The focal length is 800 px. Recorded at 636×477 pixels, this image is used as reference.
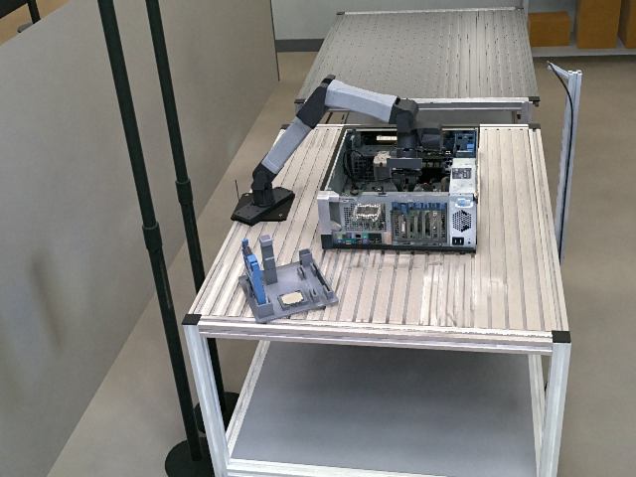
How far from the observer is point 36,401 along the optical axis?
2379mm

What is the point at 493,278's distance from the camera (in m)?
2.016

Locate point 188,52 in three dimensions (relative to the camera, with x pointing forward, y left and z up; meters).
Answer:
(3.560, 0.580, 0.833)

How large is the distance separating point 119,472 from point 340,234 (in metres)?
1.027

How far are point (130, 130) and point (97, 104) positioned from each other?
3.179ft

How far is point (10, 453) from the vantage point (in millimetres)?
2251

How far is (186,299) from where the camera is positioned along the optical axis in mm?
3192

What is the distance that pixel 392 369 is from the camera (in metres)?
2.518

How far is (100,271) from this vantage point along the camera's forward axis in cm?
277.3

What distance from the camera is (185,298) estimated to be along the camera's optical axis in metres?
3.199

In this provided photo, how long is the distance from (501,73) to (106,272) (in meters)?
1.730

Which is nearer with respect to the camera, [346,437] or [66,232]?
[346,437]

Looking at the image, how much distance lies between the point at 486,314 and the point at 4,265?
4.288 ft

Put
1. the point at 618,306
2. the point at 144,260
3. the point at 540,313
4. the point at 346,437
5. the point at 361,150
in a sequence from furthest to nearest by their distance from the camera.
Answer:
1. the point at 144,260
2. the point at 618,306
3. the point at 361,150
4. the point at 346,437
5. the point at 540,313

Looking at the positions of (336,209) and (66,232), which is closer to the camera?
(336,209)

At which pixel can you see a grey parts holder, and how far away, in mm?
(287, 280), 2068 mm

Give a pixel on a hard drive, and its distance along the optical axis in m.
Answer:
(248, 262), 1.897 m

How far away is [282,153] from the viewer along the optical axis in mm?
2252

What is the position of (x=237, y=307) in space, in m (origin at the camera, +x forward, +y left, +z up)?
(1.999, 0.203, -0.173)
